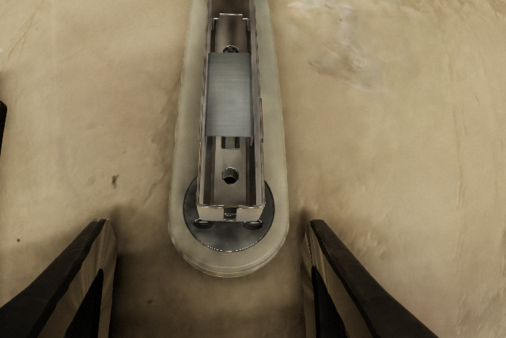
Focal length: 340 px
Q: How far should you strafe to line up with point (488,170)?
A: 4.7 in to the right
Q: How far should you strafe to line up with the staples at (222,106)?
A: 0.2 in to the right
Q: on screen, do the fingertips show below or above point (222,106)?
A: below
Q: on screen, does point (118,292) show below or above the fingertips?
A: below
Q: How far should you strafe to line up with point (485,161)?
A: 4.6 in to the right
